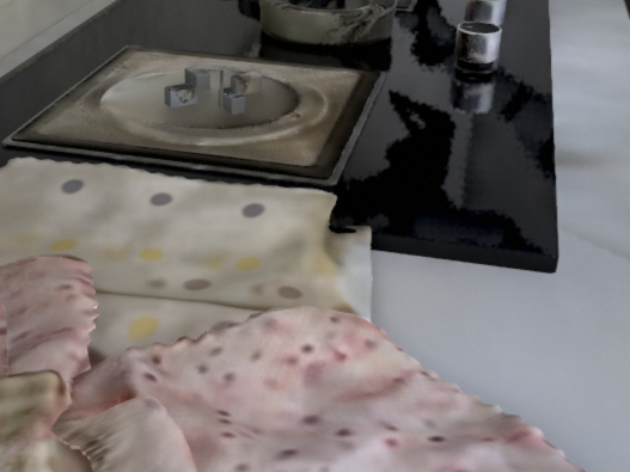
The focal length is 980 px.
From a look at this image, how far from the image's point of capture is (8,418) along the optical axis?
373mm

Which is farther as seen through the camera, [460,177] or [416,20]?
[416,20]

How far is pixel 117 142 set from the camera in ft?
2.14

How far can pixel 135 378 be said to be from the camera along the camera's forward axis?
1.338ft

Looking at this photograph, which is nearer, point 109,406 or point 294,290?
point 109,406

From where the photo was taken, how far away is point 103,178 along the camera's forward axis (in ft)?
1.95

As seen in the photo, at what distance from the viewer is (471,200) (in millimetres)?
606

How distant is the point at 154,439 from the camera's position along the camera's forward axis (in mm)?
335

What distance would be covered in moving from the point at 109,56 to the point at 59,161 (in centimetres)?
21.8

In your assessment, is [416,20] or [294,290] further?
[416,20]

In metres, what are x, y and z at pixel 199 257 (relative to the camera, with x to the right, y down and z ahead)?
(-0.064, 0.012, 0.544)

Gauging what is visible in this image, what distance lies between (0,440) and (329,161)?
1.076 feet

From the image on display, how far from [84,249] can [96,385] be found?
0.15 metres

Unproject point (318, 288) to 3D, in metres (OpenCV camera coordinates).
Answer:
(0.002, 0.027, 0.508)

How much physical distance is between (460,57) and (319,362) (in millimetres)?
445

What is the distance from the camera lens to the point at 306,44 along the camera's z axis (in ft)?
2.84

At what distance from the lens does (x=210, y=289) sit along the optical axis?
1.674 feet
